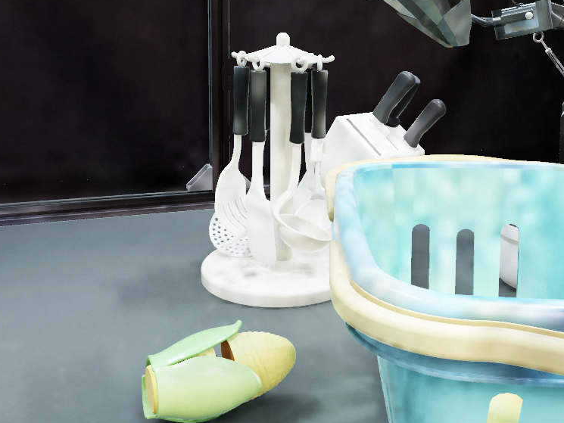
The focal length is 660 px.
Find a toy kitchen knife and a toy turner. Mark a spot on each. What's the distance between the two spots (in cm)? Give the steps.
Toy kitchen knife: at (384, 113), depth ≈ 63.0 cm
Toy turner: at (266, 255), depth ≈ 55.6 cm
Difference across the image ≈ 15.9 cm
Depth difference = 63.0 - 55.6 = 7.4 cm
Distance = √(difference across the image² + depth difference²) = √(15.9² + 7.4²) = 17.5 cm
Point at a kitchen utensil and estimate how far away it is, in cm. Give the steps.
Location: (316, 144)
Opposite edges: (317, 192), (319, 54)
Span in the image = √((319 - 317)² + (192 - 54)²) = 138 px
True span ≈ 11.6 cm
Depth = focal length × true span / span in the image = 660 × 11.6 / 138 = 55.5 cm
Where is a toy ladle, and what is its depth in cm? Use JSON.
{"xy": [297, 237], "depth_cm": 53.6}
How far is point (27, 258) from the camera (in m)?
0.611
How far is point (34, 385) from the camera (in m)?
0.407
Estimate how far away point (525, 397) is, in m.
0.252
